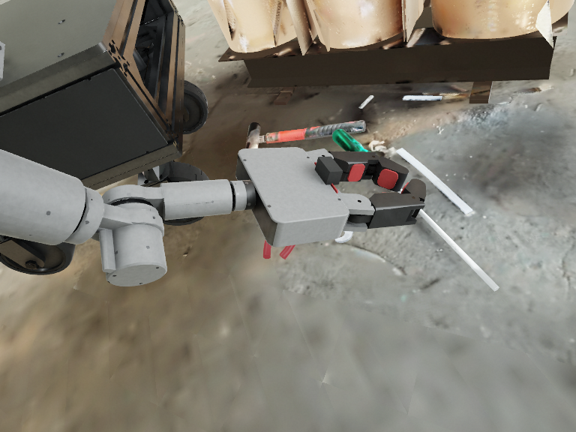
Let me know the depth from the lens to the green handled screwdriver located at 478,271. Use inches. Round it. 22
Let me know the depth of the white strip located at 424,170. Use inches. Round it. 28
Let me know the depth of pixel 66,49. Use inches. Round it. 19
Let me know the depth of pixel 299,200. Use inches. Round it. 20
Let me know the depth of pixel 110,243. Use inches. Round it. 16
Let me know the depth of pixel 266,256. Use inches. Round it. 28
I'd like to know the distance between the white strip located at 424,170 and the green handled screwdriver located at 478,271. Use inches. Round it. 9
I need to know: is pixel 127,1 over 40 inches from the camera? no
